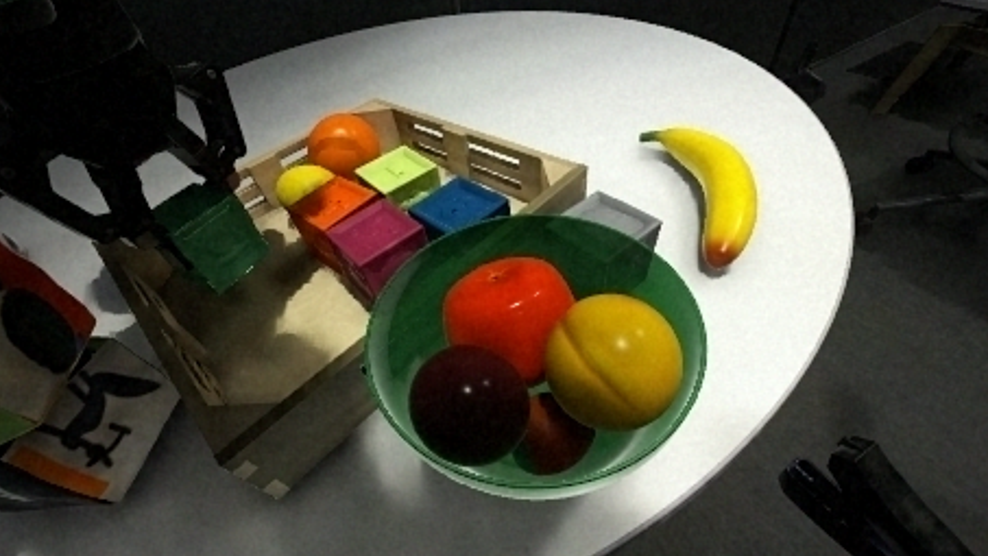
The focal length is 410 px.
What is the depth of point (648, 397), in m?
0.159
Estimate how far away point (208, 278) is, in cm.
29.2
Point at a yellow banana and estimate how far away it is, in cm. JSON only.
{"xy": [725, 168], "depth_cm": 32.2}
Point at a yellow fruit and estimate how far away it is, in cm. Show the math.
Pixel: (600, 354)
Opposite edges: (543, 363), (682, 363)
Span in pixels = 682 - 543 = 139 px
True span ≈ 5.5 cm
Depth = focal length × true span / span in pixels = 410 × 5.5 / 139 = 16.2 cm
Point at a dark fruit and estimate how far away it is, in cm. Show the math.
Pixel: (494, 404)
Opposite edges: (407, 405), (529, 405)
Span in pixels = 529 - 407 = 122 px
True span ≈ 5.1 cm
Depth = focal length × true span / span in pixels = 410 × 5.1 / 122 = 17.1 cm
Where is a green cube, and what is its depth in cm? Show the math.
Pixel: (227, 227)
Opposite edges: (176, 194), (235, 282)
Span in pixels = √((235 - 176)² + (282 - 194)²) = 106 px
True span ≈ 7.8 cm
Depth = focal length × true span / span in pixels = 410 × 7.8 / 106 = 30.2 cm
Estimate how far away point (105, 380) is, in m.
0.234
